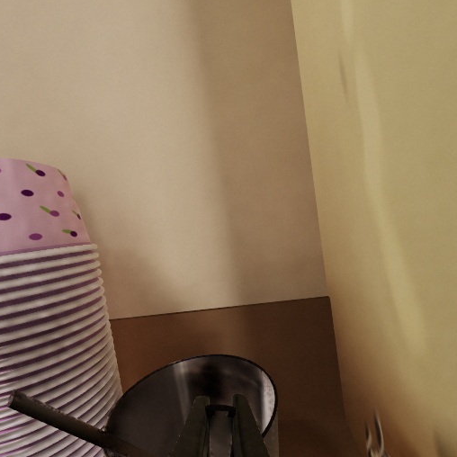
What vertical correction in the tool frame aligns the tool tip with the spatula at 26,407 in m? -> Down by 0.009 m
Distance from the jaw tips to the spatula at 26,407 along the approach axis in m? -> About 0.005 m
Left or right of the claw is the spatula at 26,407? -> Left
